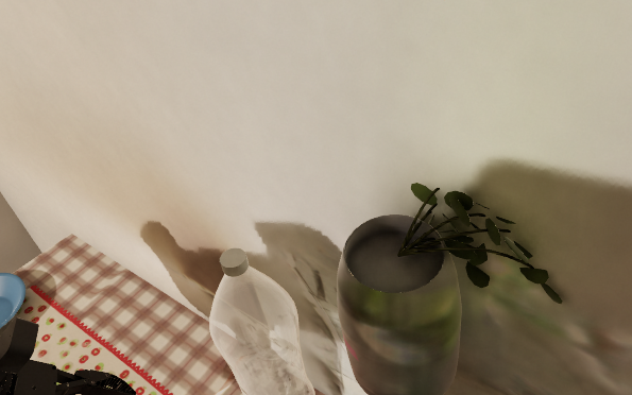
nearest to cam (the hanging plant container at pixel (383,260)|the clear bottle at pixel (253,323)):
hanging plant container
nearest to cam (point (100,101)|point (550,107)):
point (550,107)
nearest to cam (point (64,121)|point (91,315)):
point (64,121)
